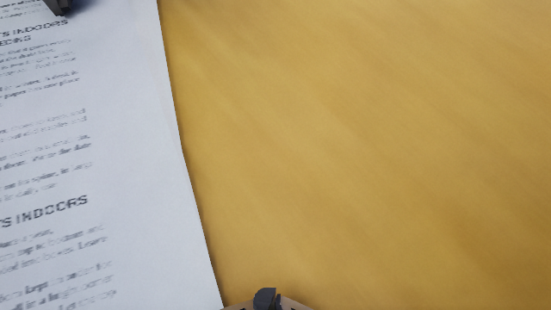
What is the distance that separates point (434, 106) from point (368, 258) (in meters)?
0.07

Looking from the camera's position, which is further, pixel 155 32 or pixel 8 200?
pixel 155 32

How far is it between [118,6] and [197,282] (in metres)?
0.15

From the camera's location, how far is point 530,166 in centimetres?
15.8

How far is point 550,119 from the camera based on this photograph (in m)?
0.17

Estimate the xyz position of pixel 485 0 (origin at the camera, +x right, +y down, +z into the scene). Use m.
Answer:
(0.108, -0.079, 0.219)

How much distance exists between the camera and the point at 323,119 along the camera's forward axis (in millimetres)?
170

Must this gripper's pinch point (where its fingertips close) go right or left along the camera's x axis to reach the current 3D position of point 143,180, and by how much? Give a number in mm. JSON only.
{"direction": "left", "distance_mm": 46}

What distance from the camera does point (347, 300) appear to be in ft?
0.42

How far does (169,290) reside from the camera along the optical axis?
0.13 meters

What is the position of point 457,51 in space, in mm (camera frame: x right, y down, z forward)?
(83, -47, 195)

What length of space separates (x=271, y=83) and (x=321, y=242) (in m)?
0.07

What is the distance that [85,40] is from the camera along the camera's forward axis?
192 millimetres

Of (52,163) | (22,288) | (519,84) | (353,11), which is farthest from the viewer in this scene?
(353,11)

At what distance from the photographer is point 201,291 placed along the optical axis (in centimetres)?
12.6

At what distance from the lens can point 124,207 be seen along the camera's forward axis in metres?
0.14

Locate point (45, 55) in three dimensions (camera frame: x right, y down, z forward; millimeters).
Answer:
(-100, -43, 186)

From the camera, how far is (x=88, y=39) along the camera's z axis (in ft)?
0.63

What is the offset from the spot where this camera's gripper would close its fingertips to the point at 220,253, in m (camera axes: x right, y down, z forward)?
(-0.017, -0.016, 0.021)

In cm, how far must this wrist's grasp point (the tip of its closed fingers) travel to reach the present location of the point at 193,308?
2.5

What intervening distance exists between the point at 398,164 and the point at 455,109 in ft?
0.13

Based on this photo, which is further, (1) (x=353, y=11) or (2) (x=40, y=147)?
(1) (x=353, y=11)

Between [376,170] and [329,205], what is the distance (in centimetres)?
2.3

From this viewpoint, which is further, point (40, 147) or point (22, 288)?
point (40, 147)

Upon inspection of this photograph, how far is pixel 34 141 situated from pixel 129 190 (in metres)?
0.04

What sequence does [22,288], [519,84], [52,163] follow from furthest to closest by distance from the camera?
1. [519,84]
2. [52,163]
3. [22,288]
